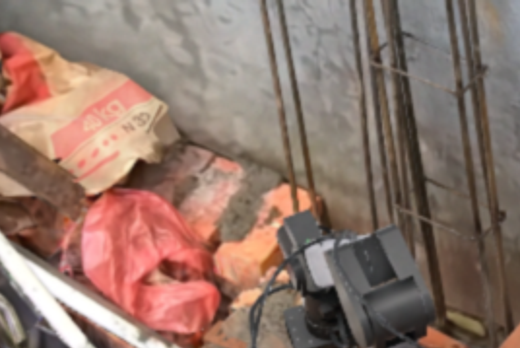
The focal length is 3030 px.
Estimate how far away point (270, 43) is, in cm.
393.5
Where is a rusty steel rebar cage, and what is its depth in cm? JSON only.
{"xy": [480, 72], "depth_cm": 385.9}
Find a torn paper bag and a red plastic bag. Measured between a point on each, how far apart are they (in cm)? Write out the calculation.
Torn paper bag: at (61, 115), depth: about 431.3 cm
Red plastic bag: at (158, 255), depth: about 421.4 cm
Difference across the image: about 25.0 cm
Depth difference = 431.3 - 421.4 = 9.9 cm
Distance = sqrt(difference across the image^2 + depth difference^2) = sqrt(25.0^2 + 9.9^2) = 26.9 cm
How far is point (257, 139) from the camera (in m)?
4.32
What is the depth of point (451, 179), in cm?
410.9
